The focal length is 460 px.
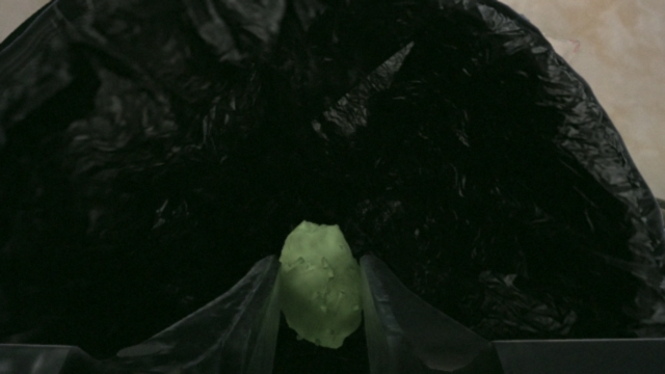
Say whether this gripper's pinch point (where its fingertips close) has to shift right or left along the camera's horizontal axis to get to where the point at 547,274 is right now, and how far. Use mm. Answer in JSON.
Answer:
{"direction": "right", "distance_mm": 88}

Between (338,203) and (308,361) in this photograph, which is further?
(338,203)

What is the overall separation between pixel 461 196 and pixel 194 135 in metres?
0.14

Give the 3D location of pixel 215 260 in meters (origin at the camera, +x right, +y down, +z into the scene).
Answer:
(-0.087, 0.055, 0.340)

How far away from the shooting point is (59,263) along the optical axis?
0.19m

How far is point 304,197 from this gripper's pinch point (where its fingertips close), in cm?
24.2

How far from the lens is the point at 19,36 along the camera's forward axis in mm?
146

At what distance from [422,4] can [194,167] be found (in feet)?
0.56

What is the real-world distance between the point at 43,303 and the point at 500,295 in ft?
0.64

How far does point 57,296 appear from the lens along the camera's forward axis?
185 millimetres

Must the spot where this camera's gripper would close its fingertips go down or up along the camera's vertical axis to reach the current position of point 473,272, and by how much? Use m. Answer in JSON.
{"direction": "down", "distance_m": 0.024}

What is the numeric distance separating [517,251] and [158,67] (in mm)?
169

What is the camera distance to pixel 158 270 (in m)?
0.26

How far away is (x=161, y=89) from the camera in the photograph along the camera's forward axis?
7.55 inches

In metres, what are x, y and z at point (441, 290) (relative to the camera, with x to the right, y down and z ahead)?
(0.066, 0.063, 0.276)

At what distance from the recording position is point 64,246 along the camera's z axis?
0.20m

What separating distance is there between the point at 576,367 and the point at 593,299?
0.15 meters

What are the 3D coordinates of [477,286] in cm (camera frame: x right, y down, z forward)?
(7.2, 4.9, 22.6)

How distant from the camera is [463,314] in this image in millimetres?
245

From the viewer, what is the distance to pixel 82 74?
0.529 ft

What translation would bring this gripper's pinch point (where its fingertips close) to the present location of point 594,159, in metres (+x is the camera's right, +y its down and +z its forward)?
(0.089, -0.028, 0.005)

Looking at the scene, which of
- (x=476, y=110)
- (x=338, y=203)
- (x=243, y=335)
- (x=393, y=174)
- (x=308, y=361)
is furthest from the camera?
(x=338, y=203)

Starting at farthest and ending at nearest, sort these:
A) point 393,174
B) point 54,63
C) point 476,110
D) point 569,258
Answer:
1. point 393,174
2. point 476,110
3. point 569,258
4. point 54,63

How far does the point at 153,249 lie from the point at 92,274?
4.5 cm

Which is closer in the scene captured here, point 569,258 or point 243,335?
point 243,335

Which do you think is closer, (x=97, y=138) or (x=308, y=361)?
(x=97, y=138)

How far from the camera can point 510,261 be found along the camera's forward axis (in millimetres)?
200
